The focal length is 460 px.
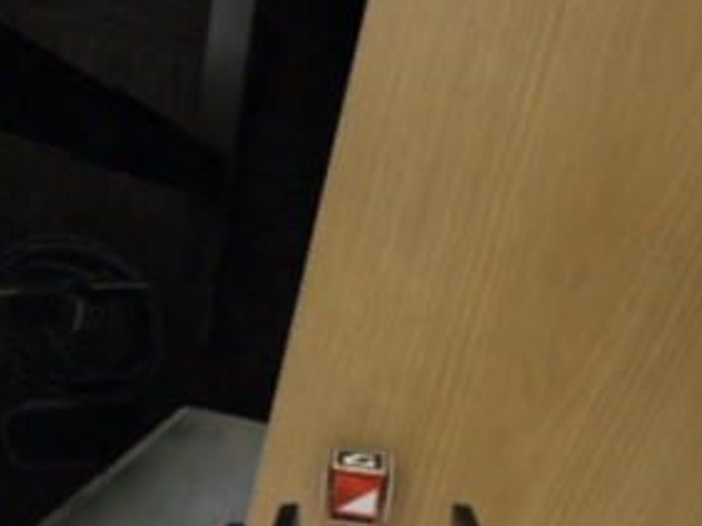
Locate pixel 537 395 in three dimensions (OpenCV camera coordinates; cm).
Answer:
(10.4, 8.0, 24.2)

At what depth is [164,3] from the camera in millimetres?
972

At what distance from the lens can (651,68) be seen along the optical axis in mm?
242

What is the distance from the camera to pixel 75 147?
18.89 inches

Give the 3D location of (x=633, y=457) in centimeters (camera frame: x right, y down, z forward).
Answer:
(16.4, 11.7, 23.8)

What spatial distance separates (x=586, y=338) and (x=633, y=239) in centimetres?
5.3

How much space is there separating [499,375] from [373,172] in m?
0.124

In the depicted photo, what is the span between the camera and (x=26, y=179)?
0.985m

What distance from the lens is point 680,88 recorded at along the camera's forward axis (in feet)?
0.791

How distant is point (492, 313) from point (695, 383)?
0.120m

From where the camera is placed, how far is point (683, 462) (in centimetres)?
23.7

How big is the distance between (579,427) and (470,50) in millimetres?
198

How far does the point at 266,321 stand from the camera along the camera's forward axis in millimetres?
957

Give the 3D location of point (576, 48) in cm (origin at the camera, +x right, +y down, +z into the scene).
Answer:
(10.4, -8.5, 24.4)

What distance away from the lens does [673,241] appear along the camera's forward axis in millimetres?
240

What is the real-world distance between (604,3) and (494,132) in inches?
2.66

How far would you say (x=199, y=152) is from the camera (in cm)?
76.1
